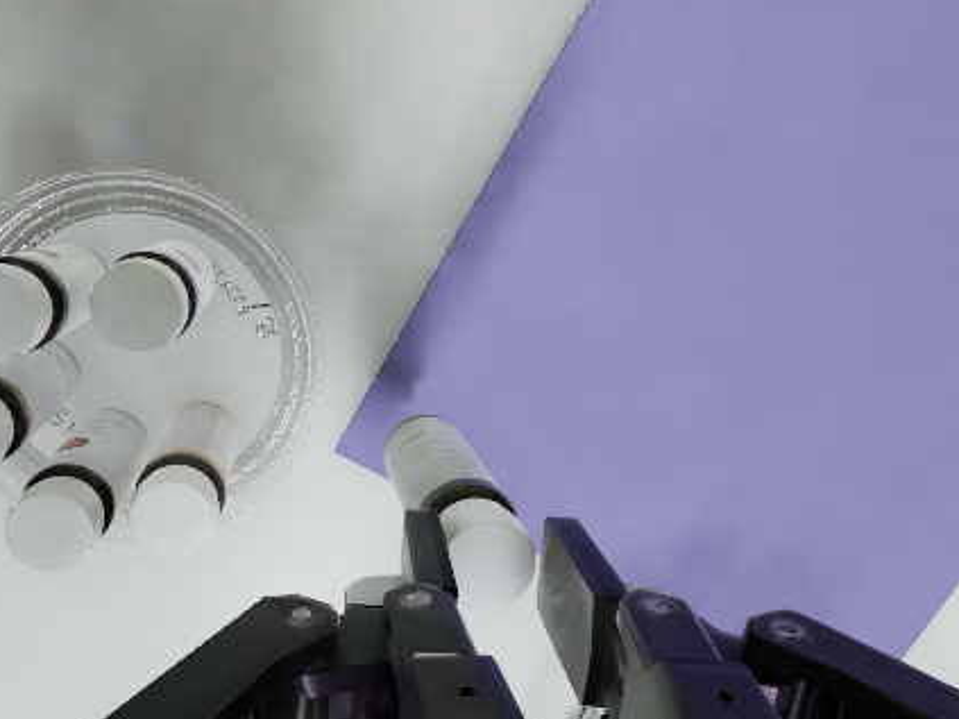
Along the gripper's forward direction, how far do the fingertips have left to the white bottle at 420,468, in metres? Around 0.030 metres to go.
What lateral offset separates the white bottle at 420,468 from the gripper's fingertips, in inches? Just about 0.4 inches to the left.
